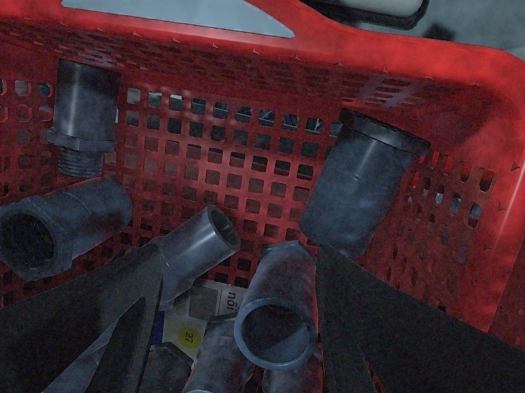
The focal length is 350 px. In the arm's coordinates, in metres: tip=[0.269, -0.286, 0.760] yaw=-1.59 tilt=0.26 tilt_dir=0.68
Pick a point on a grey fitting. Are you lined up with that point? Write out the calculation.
Grey fitting: at (344, 224)
Where the gripper would land: (315, 117)
Gap right in the picture ≈ 0.032 m
Gap up in the picture ≈ -0.005 m
Picture right, in the arm's axes = (cos(yaw), sin(yaw)) = (cos(-1.59), sin(-1.59)) = (-0.019, -1.000)
Picture up, in the arm's axes = (-sin(yaw), cos(yaw)) = (1.000, -0.019)
Move = gap right * picture right + gap up * picture up = 0.032 * (-0.019, -1.000) + (-0.005) * (1.000, -0.019) = (-0.006, -0.032) m
New position = tip + move = (0.269, -0.286) + (-0.006, -0.032) = (0.263, -0.318) m
Length of the move = sqrt((-0.006)^2 + (-0.032)^2) = 0.033 m
Lined up (within 0.02 m)? 0.033 >= 0.02, so no
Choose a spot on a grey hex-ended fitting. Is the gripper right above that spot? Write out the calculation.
Grey hex-ended fitting: at (45, 251)
Where the gripper would land: (315, 117)
Gap right in the picture ≈ -0.106 m
Gap up in the picture ≈ -0.025 m
Picture right, in the arm's axes = (cos(yaw), sin(yaw)) = (cos(-1.59), sin(-1.59)) = (-0.019, -1.000)
Picture up, in the arm's axes = (-sin(yaw), cos(yaw)) = (1.000, -0.019)
Move = gap right * picture right + gap up * picture up = -0.106 * (-0.019, -1.000) + (-0.025) * (1.000, -0.019) = (-0.023, 0.106) m
New position = tip + move = (0.269, -0.286) + (-0.023, 0.106) = (0.246, -0.180) m
Length of the move = sqrt((-0.023)^2 + 0.106^2) = 0.108 m
Lined up (within 0.02 m)? 0.108 >= 0.02, so no
